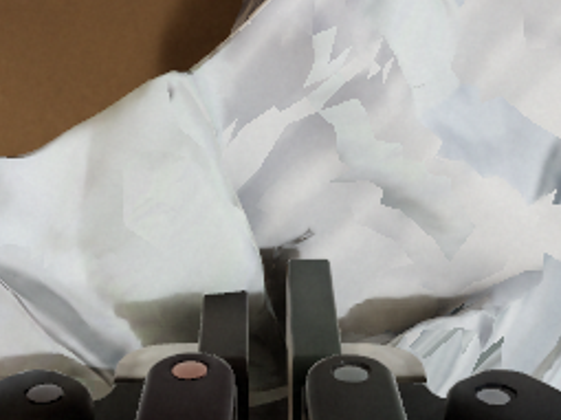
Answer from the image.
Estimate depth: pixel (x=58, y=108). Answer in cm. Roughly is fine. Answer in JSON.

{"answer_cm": 35}

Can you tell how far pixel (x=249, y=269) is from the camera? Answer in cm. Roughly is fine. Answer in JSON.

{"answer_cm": 19}

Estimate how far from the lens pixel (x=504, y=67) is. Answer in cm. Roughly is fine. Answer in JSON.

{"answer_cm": 21}

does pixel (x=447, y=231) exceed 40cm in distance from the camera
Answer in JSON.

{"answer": false}

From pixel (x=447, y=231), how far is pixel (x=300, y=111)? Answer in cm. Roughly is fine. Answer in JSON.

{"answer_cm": 4}

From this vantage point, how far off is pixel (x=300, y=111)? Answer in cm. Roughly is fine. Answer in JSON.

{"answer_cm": 19}

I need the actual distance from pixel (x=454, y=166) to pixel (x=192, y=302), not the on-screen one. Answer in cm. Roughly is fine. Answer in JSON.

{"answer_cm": 5}

